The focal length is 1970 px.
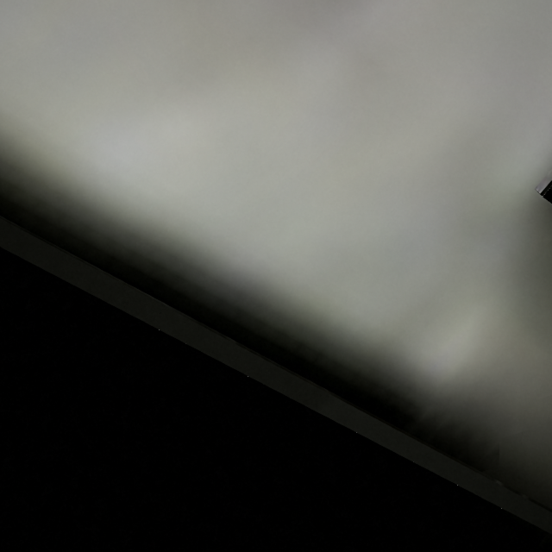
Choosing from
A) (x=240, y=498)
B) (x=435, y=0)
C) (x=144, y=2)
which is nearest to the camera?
(x=144, y=2)

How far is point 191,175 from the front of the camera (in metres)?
2.841

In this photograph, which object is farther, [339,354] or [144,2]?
[339,354]

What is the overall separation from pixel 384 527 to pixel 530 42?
94.1 centimetres

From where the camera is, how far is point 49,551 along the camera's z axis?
3.132 meters

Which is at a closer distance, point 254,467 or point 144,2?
point 144,2

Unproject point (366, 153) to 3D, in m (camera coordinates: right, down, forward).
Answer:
(0.137, -0.183, 2.962)

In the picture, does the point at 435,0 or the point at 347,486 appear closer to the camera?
the point at 435,0

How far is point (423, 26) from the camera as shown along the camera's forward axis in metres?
2.874

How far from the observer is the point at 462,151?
3.043 metres

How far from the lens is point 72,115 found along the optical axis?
2.696 meters

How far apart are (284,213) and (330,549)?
2.424ft

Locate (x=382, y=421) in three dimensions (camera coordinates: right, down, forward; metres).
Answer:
(0.177, 0.242, 3.284)

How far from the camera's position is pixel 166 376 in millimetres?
3034

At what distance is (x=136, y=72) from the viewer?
2.704 metres

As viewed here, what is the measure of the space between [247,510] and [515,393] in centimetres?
51.3

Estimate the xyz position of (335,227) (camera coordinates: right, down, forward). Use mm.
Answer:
(92, -74, 3016)

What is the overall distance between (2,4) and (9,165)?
24.5 centimetres

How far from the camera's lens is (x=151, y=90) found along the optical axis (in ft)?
8.959

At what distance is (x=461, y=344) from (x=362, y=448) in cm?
24.2

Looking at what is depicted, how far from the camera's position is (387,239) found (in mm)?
3076

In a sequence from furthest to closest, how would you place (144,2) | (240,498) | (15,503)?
(240,498), (15,503), (144,2)

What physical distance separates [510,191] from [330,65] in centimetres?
44.8
